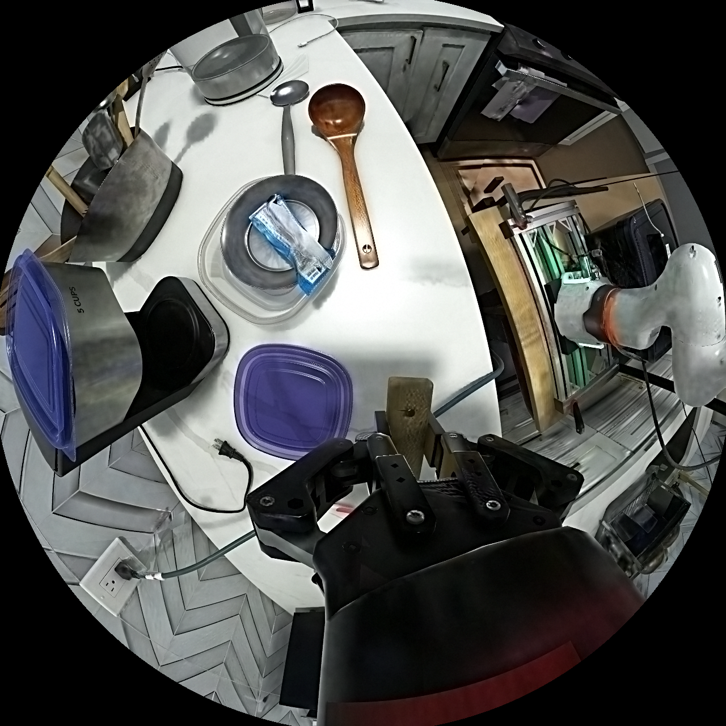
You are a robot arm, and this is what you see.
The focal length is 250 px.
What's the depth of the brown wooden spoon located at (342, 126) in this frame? approximately 0.251 metres
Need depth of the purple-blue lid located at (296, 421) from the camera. approximately 0.344 metres
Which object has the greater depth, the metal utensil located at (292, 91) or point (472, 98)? point (472, 98)
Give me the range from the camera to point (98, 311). approximately 0.115 metres
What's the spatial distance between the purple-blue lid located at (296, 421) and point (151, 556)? approximately 0.398 metres
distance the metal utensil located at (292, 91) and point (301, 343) approximately 0.430 metres
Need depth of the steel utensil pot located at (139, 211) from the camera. approximately 0.211 metres
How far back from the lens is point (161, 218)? approximately 0.262 metres
